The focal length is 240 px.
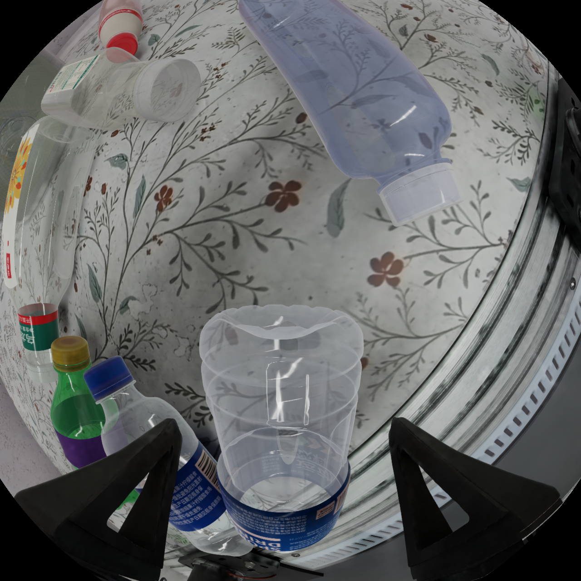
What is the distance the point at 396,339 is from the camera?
112 mm

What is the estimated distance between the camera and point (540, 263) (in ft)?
0.31

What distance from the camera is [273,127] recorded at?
110 mm

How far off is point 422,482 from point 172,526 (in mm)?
310

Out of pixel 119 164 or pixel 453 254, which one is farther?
pixel 119 164

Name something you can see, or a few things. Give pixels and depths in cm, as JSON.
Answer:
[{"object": "clear plastic bottle", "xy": [279, 354], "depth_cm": 5.9}]

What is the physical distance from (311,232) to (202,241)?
58 mm

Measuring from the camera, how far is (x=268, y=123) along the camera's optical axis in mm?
110

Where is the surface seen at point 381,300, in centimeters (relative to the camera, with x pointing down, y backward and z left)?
(0.5, -11.2, -4.5)

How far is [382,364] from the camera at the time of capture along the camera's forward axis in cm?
11.5

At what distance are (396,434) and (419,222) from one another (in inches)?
3.98

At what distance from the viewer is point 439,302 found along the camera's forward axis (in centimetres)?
10.8

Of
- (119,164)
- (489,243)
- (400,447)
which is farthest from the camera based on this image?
(119,164)

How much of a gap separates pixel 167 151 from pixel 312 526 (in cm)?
21.5

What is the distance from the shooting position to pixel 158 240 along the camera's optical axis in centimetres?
12.5

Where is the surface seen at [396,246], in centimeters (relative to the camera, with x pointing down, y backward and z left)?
(-2.2, -10.8, -5.2)

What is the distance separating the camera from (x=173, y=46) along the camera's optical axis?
111mm

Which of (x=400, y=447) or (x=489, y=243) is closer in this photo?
(x=400, y=447)
